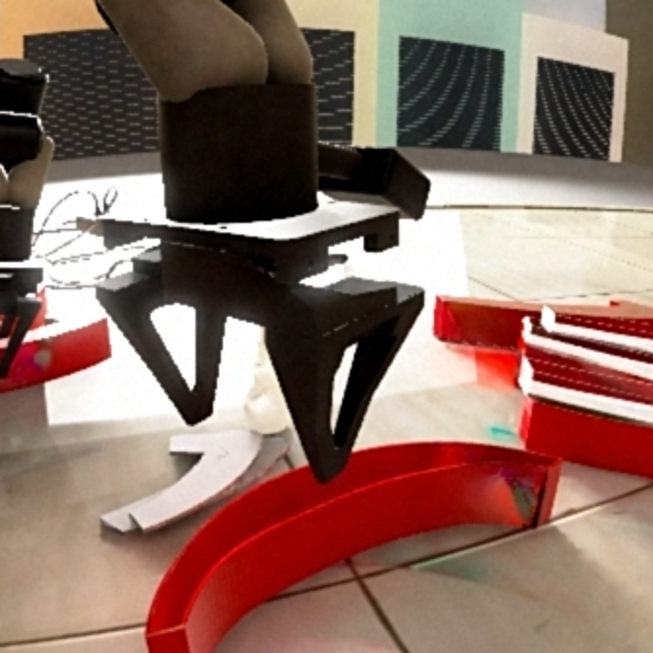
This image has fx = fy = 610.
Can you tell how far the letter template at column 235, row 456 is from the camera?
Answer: The depth at the letter template at column 235, row 456 is 396 mm.
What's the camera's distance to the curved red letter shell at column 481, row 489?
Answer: The distance from the camera to the curved red letter shell at column 481, row 489 is 328 mm.
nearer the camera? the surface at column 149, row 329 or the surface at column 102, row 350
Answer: Of the surface at column 102, row 350 and the surface at column 149, row 329, the one nearer the lens is the surface at column 149, row 329.
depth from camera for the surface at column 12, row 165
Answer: The surface at column 12, row 165 lies at roughly 466 mm from the camera.
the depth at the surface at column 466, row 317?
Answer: In camera coordinates, the surface at column 466, row 317 has a depth of 607 mm.
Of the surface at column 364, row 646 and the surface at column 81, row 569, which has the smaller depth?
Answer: Of the surface at column 81, row 569 and the surface at column 364, row 646, the one nearer the lens is the surface at column 364, row 646.
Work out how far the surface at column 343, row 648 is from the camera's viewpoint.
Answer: The range from the camera to the surface at column 343, row 648 is 249 mm.
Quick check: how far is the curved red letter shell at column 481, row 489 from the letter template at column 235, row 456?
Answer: Taking depth into account, the curved red letter shell at column 481, row 489 and the letter template at column 235, row 456 are 163 mm apart.
